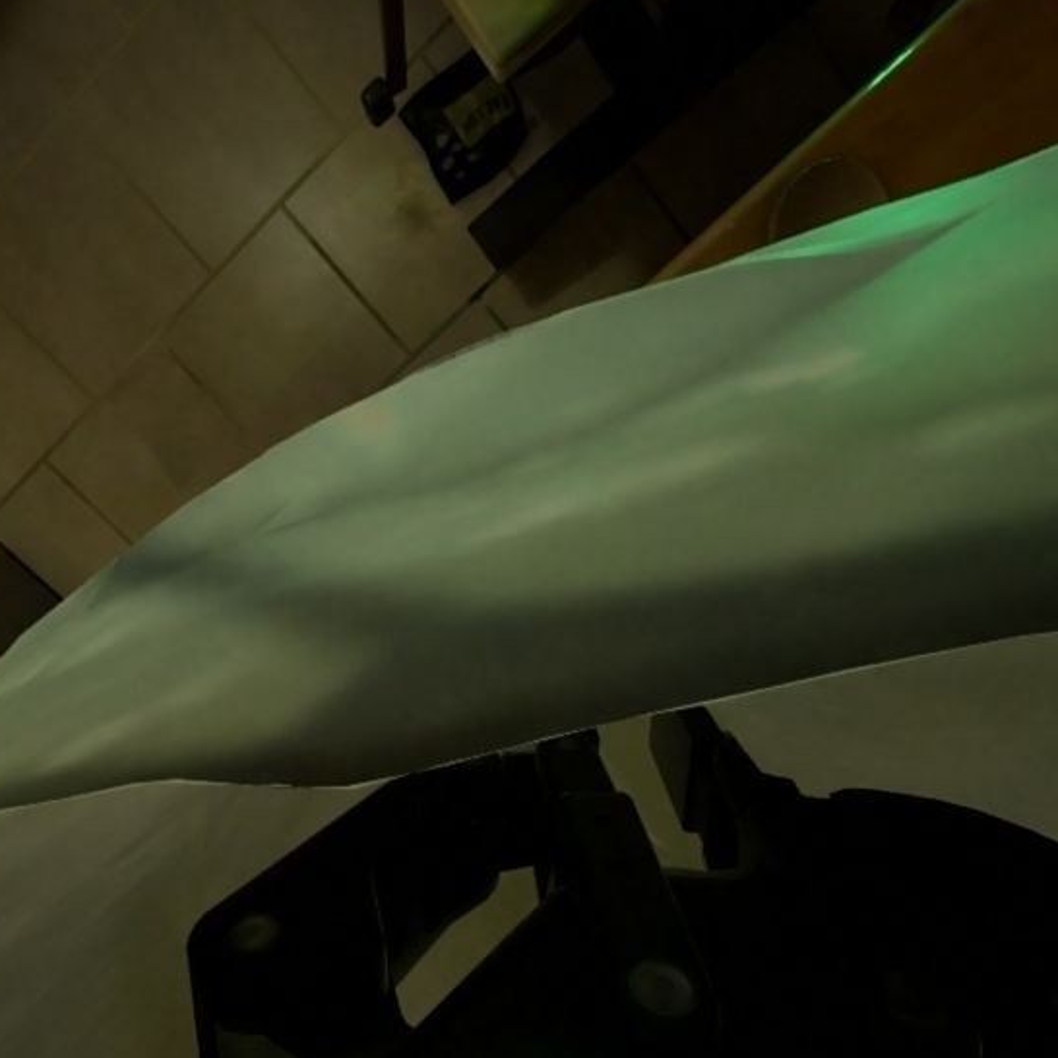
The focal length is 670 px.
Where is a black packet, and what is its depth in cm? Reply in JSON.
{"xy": [491, 128], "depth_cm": 103.0}
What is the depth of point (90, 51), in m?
1.03
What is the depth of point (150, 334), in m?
1.14
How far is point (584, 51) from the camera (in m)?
1.02
